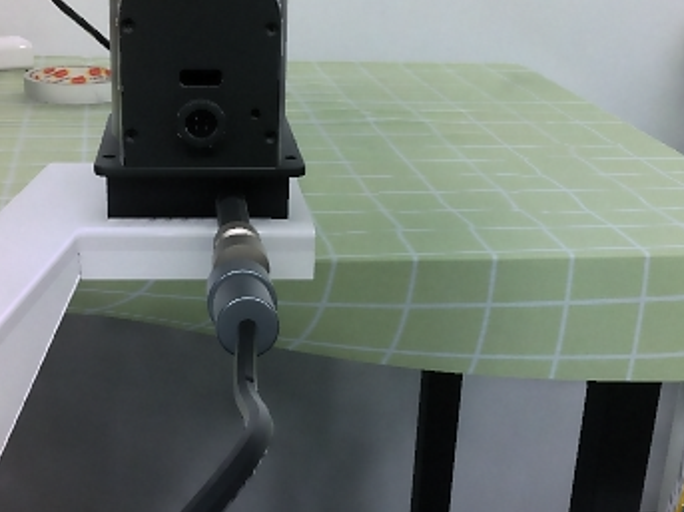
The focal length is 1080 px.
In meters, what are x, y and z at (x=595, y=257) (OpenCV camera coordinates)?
(0.150, 0.001, 0.642)

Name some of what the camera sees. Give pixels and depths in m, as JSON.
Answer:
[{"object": "white tape roll", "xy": [52, 78], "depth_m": 0.996}, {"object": "white block", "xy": [16, 54], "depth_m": 1.047}]

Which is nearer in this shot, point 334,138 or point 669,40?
point 334,138

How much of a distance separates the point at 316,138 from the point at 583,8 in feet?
1.840

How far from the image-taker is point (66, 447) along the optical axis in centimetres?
136.1

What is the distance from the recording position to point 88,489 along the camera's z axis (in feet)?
4.555

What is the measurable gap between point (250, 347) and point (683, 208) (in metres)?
0.518

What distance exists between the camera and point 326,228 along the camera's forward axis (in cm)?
66.3

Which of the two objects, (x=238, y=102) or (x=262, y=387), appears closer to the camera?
(x=238, y=102)

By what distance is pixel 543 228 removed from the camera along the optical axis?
26.87 inches

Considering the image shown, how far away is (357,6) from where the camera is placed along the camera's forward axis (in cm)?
123.7

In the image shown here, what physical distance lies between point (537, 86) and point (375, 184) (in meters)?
0.412

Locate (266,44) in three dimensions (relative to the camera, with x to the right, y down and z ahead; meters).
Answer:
(-0.028, -0.077, 0.394)

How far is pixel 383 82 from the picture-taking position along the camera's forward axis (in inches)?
42.98

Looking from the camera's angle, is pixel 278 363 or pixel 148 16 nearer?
pixel 148 16

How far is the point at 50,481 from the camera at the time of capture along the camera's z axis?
1.374 m

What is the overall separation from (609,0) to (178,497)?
0.830 m

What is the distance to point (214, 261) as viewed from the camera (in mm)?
356
